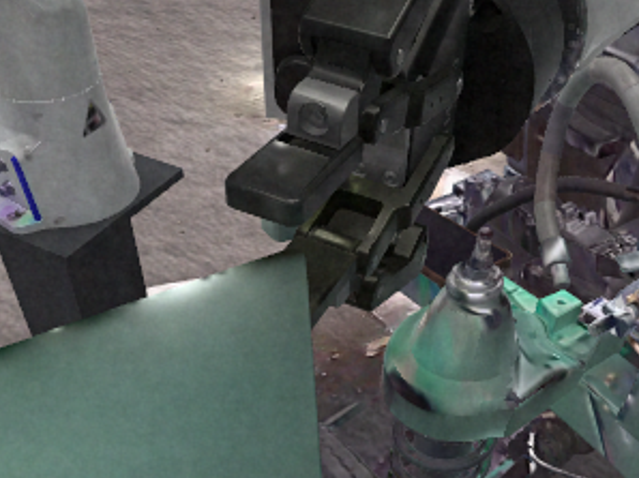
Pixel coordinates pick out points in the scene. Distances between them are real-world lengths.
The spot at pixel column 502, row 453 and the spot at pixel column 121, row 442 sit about 96.6cm from each other.
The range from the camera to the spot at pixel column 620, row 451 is 50.0cm.
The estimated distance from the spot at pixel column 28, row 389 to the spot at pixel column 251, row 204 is 6.5cm.
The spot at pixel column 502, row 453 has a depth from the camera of 102.6cm.
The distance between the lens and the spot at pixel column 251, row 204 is 18.3cm.
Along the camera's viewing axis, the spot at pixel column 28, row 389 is 16.0cm out.
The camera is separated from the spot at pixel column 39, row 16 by 72.8cm.
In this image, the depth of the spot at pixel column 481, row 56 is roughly 26.9cm.
